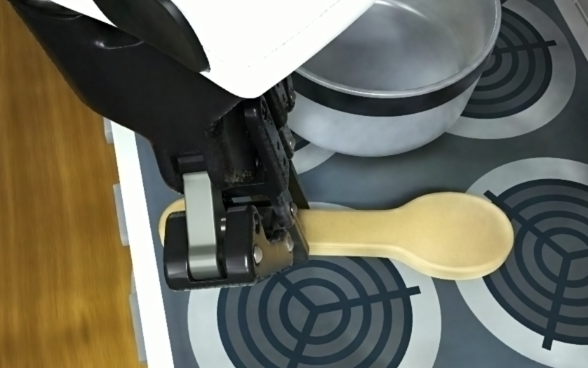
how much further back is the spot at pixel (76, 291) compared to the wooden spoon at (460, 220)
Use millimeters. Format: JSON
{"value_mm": 580}

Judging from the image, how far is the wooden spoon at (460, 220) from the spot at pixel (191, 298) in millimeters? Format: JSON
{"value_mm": 128}

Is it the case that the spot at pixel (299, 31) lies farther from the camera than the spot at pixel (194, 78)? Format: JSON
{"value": false}

